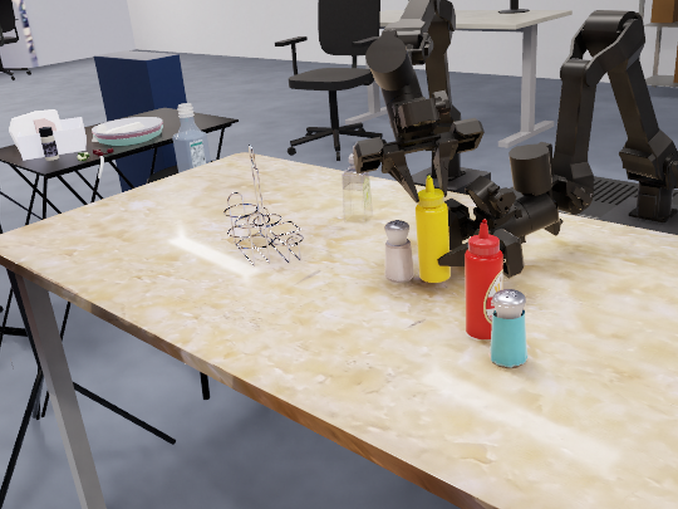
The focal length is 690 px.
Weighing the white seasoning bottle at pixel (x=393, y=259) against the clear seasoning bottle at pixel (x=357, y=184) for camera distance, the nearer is the white seasoning bottle.
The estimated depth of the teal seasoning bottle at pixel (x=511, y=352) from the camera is 0.82 m.
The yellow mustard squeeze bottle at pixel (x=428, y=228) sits 0.98 m from the camera.
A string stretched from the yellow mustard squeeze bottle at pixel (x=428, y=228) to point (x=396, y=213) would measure 0.35 m.
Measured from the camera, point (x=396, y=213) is 1.33 m away.
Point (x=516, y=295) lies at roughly 0.81 m from the camera.
